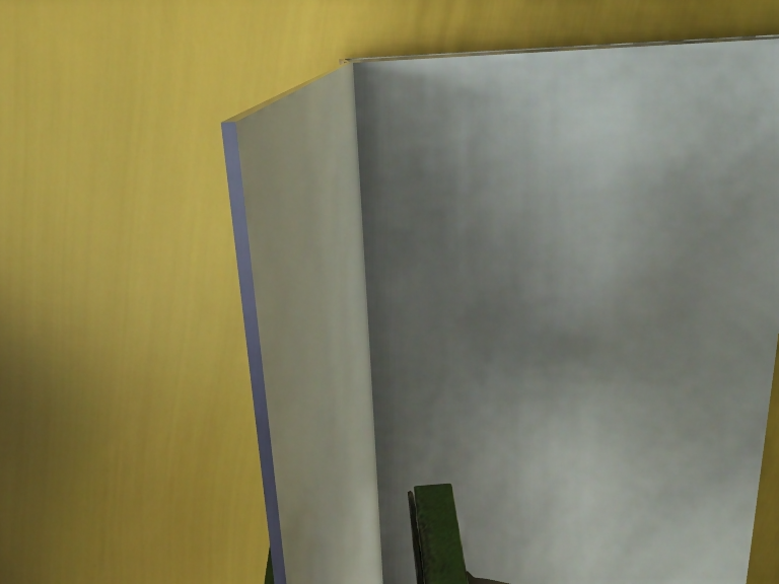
<question>sideways move needed to align with the surface at [5, 378]?</question>
<answer>Left: 13 centimeters</answer>
<question>Is the surface at [10, 7] left or right of the robot hand?</question>
<answer>Left</answer>
<question>How far is the surface at [176, 506] laterally from where the fingertips are?</question>
<answer>Left: 7 centimeters</answer>
